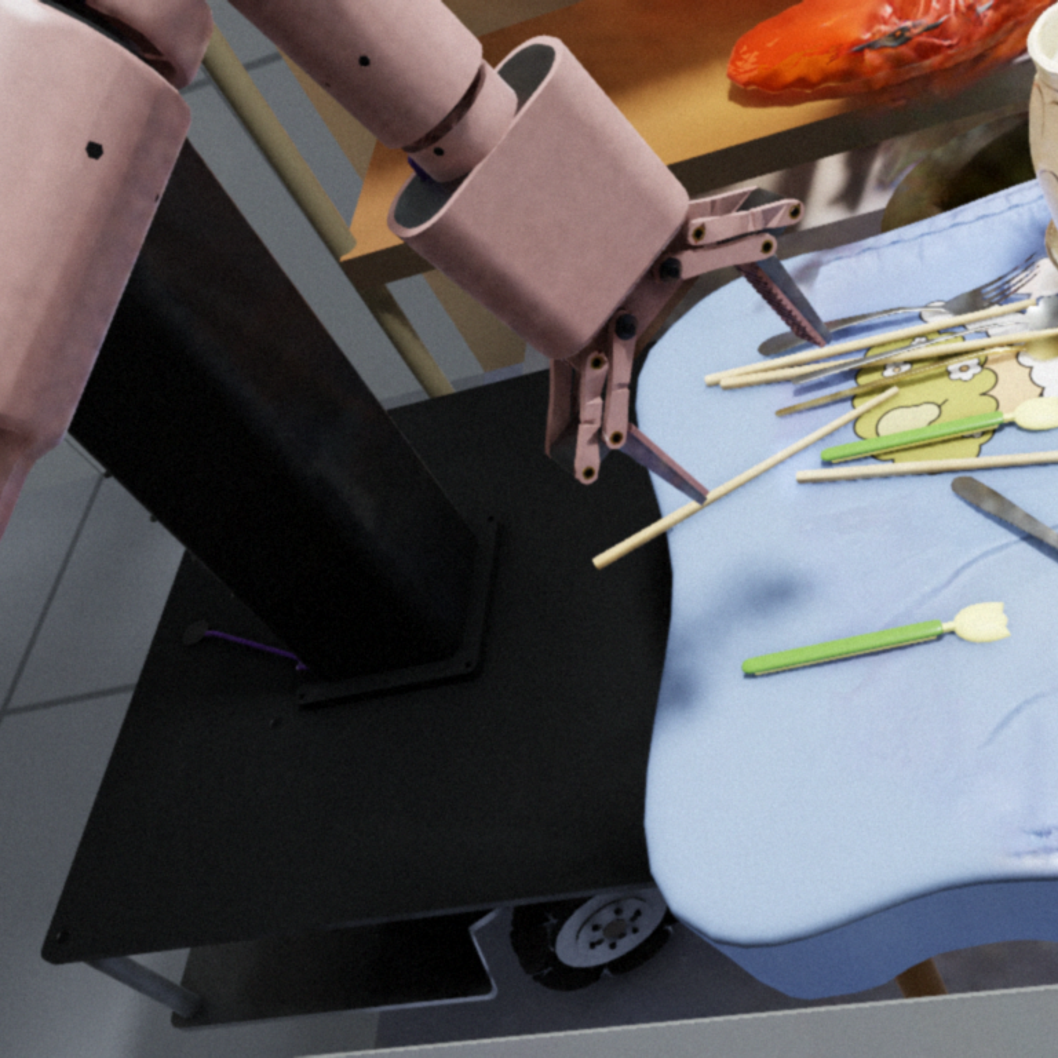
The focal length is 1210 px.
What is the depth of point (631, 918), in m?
1.079
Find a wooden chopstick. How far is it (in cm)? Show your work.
Pixel: (901, 334)
Edges: (705, 381), (1035, 302)
Apparent span = sqrt((1035 - 705)^2 + (381 - 302)^2) = 339 px
Physical span: about 21.5 cm
Depth = focal length * physical span / apparent span = 1210 * 21.5 / 339 = 76.7 cm
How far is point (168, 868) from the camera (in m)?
0.987
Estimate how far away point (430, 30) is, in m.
0.388
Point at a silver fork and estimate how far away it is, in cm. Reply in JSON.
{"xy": [962, 305], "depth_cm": 77.7}
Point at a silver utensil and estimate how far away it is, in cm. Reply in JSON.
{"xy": [1051, 310], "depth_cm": 74.5}
